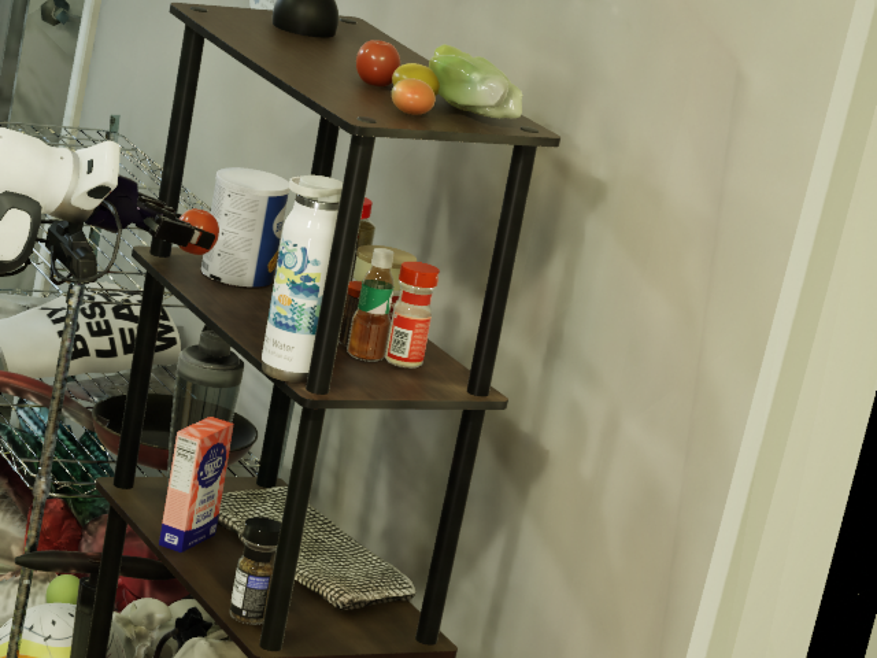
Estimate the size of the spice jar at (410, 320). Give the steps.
Real size: about 13.7 cm
Edges: (403, 367), (421, 262)
Size in pixels = sqrt((421 - 403)^2 + (367 - 262)^2) = 107 px
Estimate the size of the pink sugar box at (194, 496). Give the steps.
Real size: about 18.3 cm
Edges: (185, 551), (207, 418)
Size in pixels = sqrt((207 - 185)^2 + (551 - 418)^2) = 135 px
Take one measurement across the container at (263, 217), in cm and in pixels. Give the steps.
Real size: about 13.3 cm
Edges: (234, 287), (251, 194)
Size in pixels = sqrt((251 - 234)^2 + (287 - 194)^2) = 95 px
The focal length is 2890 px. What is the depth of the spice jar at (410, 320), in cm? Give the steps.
Distance = focal length * real size / size in pixels = 2890 * 13.7 / 107 = 370.0 cm
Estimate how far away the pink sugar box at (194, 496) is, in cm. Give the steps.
Distance = focal length * real size / size in pixels = 2890 * 18.3 / 135 = 391.8 cm
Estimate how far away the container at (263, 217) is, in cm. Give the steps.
Distance = focal length * real size / size in pixels = 2890 * 13.3 / 95 = 404.6 cm
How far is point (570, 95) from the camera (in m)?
3.80
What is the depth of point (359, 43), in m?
3.91
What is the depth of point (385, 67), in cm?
365.5
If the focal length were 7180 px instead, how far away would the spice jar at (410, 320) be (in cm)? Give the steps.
Distance = focal length * real size / size in pixels = 7180 * 13.7 / 107 = 919.3 cm
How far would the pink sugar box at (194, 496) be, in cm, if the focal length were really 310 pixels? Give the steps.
Distance = focal length * real size / size in pixels = 310 * 18.3 / 135 = 42.0 cm
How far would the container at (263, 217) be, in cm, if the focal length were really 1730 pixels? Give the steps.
Distance = focal length * real size / size in pixels = 1730 * 13.3 / 95 = 242.2 cm
